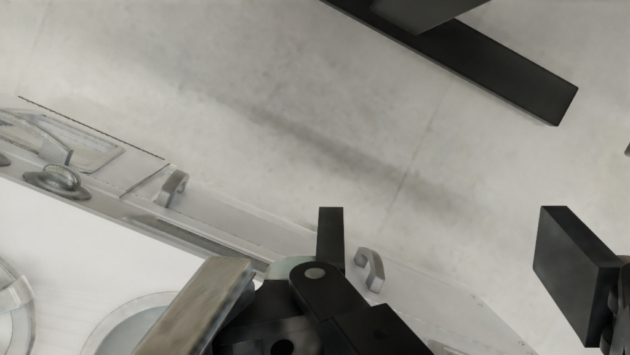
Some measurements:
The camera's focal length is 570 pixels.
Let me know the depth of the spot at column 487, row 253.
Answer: 37.5 inches.
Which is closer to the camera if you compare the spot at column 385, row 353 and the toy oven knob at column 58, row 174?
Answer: The spot at column 385, row 353.
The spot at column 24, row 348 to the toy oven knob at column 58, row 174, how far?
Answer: 5.7 inches.
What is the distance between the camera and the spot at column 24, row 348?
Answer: 17.9 inches.
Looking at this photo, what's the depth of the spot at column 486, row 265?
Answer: 37.6 inches.
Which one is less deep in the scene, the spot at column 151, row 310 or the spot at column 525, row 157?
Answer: The spot at column 151, row 310.
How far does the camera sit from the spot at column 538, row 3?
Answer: 35.5 inches.
